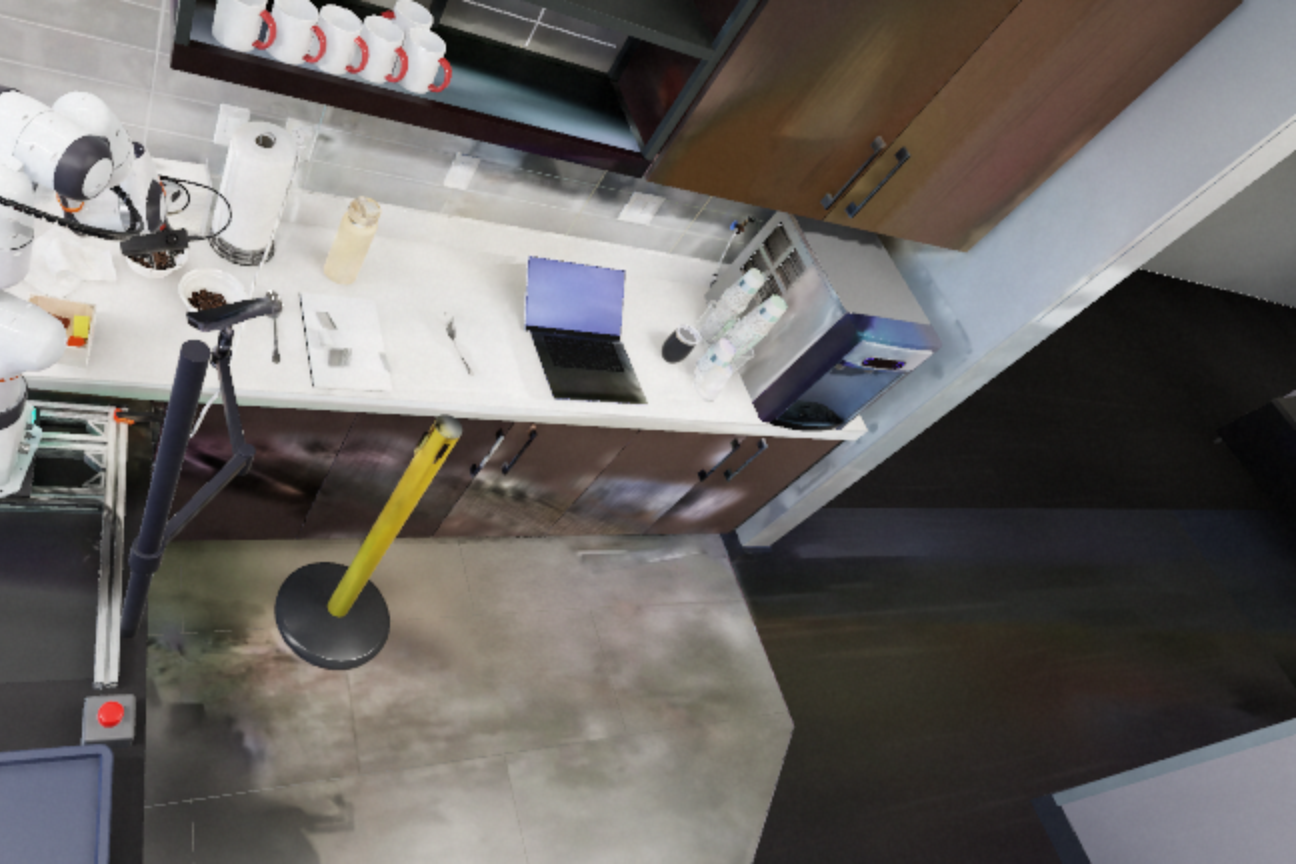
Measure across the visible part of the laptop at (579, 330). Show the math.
Actual span ≈ 42.1 cm
Edge pixels: (568, 262), (592, 401)
Apparent span = √((592 - 568)² + (401 - 262)²) = 141 px
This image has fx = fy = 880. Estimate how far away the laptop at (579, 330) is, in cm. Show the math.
Depth = focal length · actual span / apparent span = 880 · 42.1 / 141 = 262.8 cm
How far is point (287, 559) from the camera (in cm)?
277.5
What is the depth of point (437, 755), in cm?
262.3
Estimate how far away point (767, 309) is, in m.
2.665
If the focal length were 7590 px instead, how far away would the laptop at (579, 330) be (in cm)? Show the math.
Depth = focal length · actual span / apparent span = 7590 · 42.1 / 141 = 2266.2 cm
